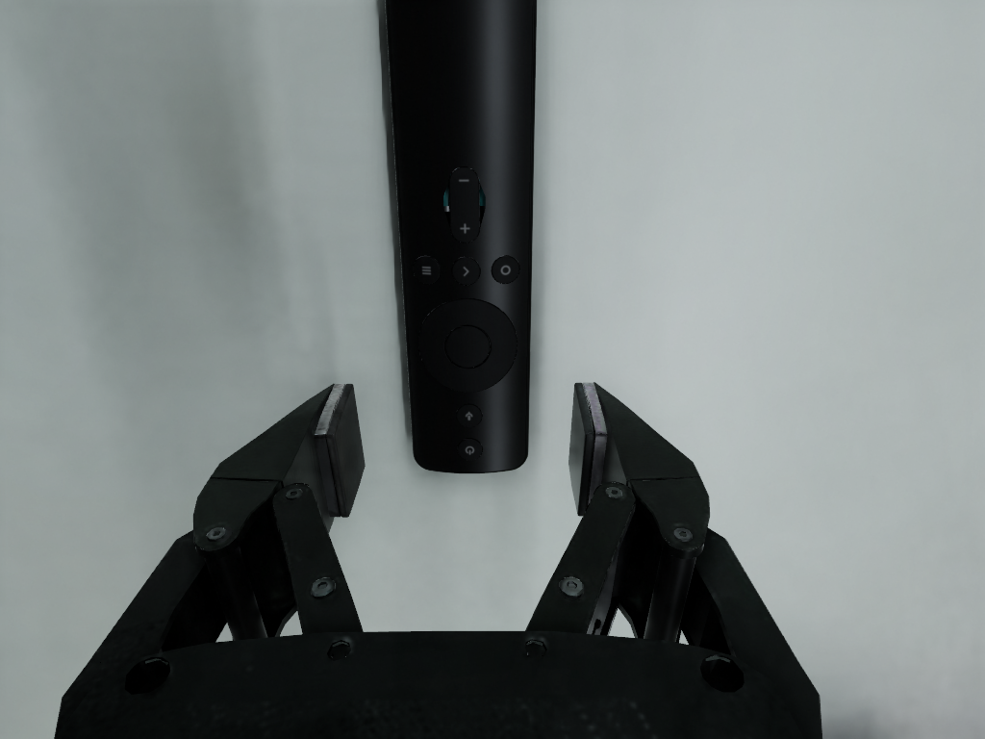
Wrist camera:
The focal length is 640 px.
Question: What's the camera depth reading for the black remote control at pixel <457, 180>? Tell me briefly.
Answer: Along the camera's viewing axis, the black remote control at pixel <457, 180> is 0.166 metres out.

Question: What's the camera depth reading for the surface at <527, 170>? Tell me briefly.
Answer: Along the camera's viewing axis, the surface at <527, 170> is 0.168 metres out.

Question: What's the camera depth reading for the surface at <499, 69>? Tell me briefly.
Answer: Along the camera's viewing axis, the surface at <499, 69> is 0.157 metres out.

Question: What's the camera depth reading for the surface at <508, 249>? Tell me briefly.
Answer: Along the camera's viewing axis, the surface at <508, 249> is 0.174 metres out.

